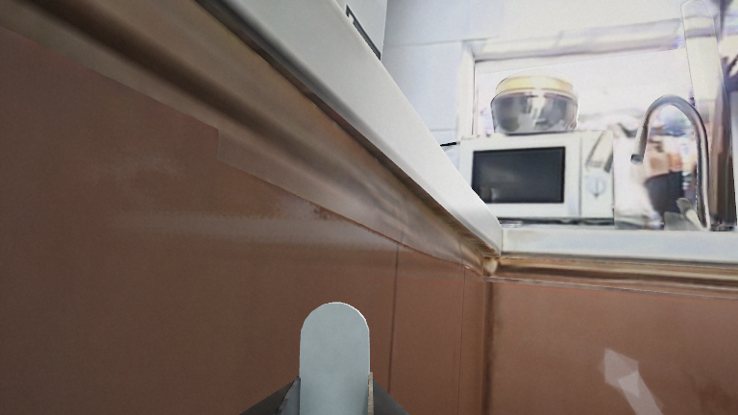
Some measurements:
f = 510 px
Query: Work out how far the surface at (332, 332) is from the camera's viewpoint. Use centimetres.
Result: 9.5 cm
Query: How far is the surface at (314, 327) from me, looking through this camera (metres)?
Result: 0.095 m
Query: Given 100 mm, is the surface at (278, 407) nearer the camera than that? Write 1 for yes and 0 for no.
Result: 1
